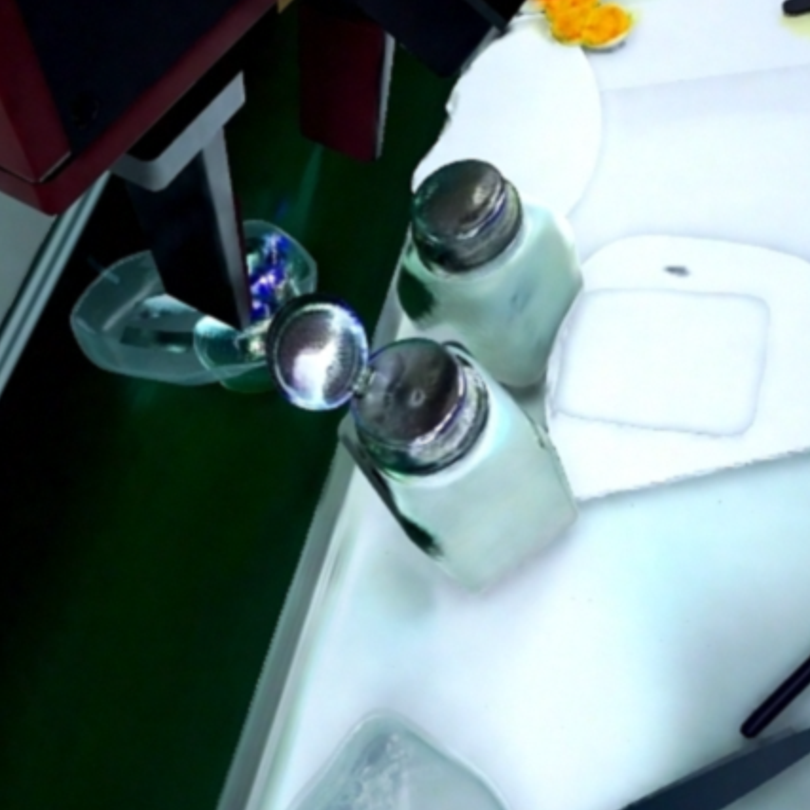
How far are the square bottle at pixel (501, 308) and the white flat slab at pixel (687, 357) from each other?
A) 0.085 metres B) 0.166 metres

A)

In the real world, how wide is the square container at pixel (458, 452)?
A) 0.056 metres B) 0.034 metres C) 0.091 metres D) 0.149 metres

A)

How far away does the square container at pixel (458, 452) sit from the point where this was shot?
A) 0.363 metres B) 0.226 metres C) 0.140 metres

B)

